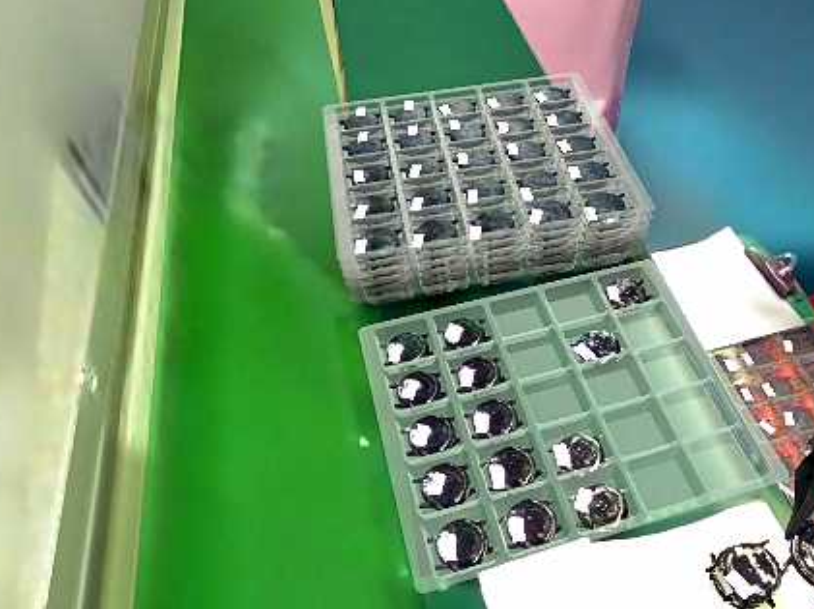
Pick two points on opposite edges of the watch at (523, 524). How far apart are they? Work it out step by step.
Real size ≈ 4.4 cm
Opposite edges: (506, 531), (554, 514)
Size in the image = sqrt((554 - 506)^2 + (531 - 514)^2) = 51 px
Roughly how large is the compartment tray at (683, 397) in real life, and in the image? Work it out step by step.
Real size ≈ 33.7 cm
Opposite edges: (387, 461), (726, 377)
Size in the image = sqrt((726 - 387)^2 + (461 - 377)^2) = 349 px
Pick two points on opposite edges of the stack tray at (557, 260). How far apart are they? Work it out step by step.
Real size ≈ 33.3 cm
Opposite edges: (348, 293), (643, 245)
Size in the image = sqrt((643 - 348)^2 + (293 - 245)^2) = 299 px
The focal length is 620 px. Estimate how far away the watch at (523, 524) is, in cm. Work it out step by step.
Distance = focal length * real size / size in the image = 620 * 4.4 / 51 = 53.5 cm
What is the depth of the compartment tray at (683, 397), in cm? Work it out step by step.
Distance = focal length * real size / size in the image = 620 * 33.7 / 349 = 59.9 cm
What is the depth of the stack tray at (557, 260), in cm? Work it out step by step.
Distance = focal length * real size / size in the image = 620 * 33.3 / 299 = 69.1 cm
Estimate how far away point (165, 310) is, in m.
0.70
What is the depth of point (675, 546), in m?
0.53
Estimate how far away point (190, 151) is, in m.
0.87
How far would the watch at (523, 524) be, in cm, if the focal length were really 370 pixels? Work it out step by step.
Distance = focal length * real size / size in the image = 370 * 4.4 / 51 = 31.9 cm
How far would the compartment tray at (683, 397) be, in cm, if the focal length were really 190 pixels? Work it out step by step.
Distance = focal length * real size / size in the image = 190 * 33.7 / 349 = 18.3 cm
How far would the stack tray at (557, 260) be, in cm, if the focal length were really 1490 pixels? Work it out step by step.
Distance = focal length * real size / size in the image = 1490 * 33.3 / 299 = 165.9 cm
